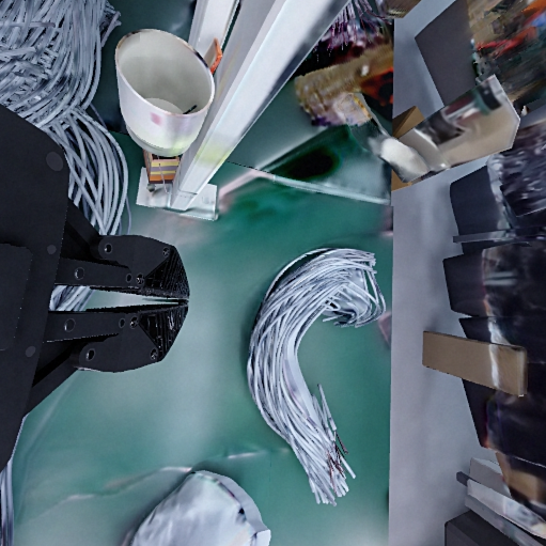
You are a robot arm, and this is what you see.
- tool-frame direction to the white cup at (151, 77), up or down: up
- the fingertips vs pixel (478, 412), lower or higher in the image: higher
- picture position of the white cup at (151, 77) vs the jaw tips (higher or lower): higher
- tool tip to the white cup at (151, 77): 230 millimeters
